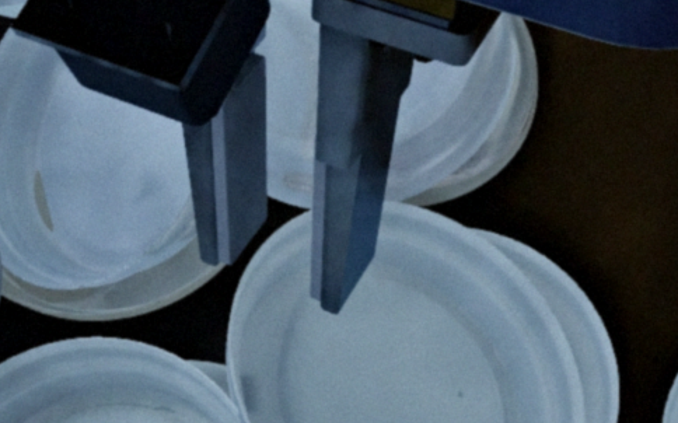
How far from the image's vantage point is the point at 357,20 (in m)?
0.179

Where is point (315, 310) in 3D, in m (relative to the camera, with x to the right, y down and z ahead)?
(-0.006, 0.024, 0.281)

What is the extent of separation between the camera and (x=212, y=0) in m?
0.153

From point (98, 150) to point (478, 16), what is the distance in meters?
0.160

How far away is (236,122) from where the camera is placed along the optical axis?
0.230 m

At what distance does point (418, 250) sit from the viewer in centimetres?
29.6

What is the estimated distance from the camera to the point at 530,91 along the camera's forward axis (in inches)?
12.17

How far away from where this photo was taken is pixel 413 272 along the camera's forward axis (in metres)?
0.301

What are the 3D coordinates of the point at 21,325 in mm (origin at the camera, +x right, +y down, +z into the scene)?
(-85, 31, 309)

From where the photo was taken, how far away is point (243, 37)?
6.52 inches

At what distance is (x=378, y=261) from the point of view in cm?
29.9

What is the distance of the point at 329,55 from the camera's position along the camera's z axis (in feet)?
0.630

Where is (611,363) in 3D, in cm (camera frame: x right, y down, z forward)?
(6.8, 3.8, 28.4)
